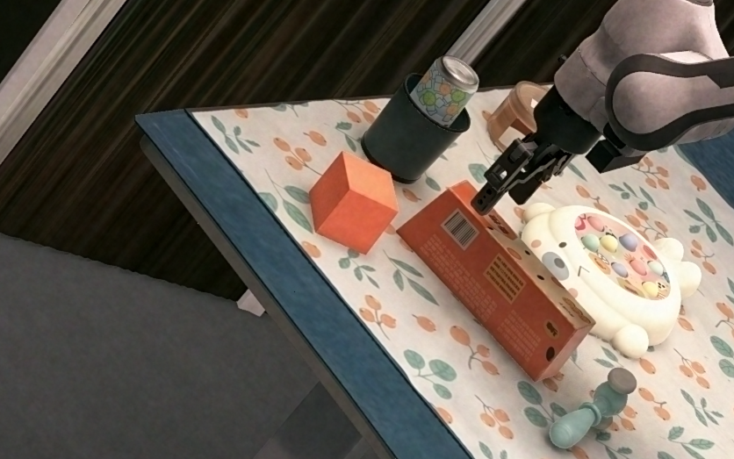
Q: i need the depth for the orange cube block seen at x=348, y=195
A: approx. 12.7 ft
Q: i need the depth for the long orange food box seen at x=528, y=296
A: approx. 12.9 ft
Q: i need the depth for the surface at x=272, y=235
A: approx. 12.6 ft
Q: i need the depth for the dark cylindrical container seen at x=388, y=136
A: approx. 13.4 ft
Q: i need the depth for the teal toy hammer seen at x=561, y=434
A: approx. 12.7 ft
